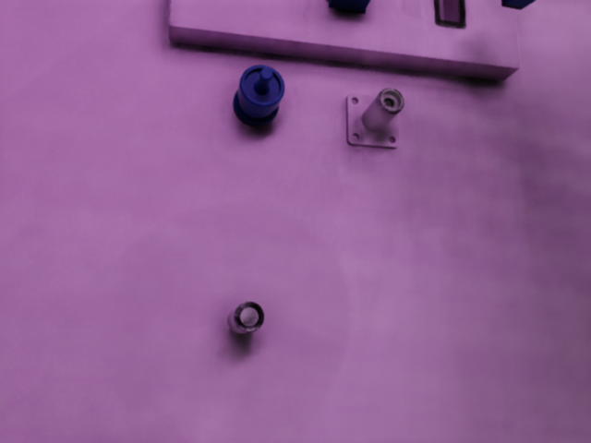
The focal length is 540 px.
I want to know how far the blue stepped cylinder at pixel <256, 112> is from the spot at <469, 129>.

3.0 inches

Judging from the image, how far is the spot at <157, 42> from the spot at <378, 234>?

3.6 inches

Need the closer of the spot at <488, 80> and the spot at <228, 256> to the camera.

The spot at <228, 256>

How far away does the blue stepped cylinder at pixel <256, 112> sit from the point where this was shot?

6.2 inches

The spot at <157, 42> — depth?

6.6 inches

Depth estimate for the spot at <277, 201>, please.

6.5 inches

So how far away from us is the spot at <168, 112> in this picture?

6.4 inches

